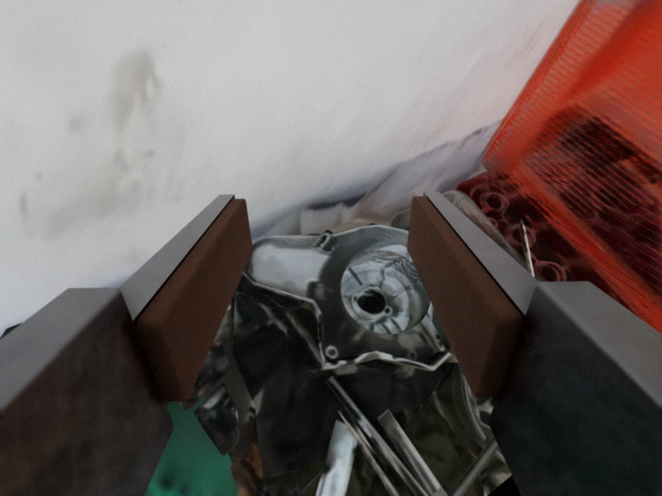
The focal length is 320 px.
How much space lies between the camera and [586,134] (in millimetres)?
366

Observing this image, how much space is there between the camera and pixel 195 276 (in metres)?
0.050

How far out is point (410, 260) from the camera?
323 millimetres

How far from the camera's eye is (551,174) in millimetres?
423

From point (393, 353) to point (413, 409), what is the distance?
89 millimetres

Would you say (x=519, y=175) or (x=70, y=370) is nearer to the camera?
(x=70, y=370)

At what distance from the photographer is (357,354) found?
0.273m

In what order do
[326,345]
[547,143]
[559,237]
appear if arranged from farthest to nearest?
[559,237] > [547,143] > [326,345]

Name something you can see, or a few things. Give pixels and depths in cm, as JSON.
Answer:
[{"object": "flat silver-grey bar", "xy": [390, 422], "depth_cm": 30.7}]

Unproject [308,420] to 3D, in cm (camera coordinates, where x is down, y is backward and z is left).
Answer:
(15.7, -29.2, 2.1)

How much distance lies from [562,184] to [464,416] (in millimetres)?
314

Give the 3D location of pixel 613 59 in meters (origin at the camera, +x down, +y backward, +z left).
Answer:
(-0.187, -0.317, -0.279)

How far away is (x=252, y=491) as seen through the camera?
1.013 feet

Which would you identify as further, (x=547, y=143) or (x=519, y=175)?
(x=519, y=175)

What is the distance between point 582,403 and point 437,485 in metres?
0.333

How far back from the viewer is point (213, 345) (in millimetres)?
357

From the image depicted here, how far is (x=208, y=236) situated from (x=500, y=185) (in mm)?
539

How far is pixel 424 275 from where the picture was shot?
0.231ft
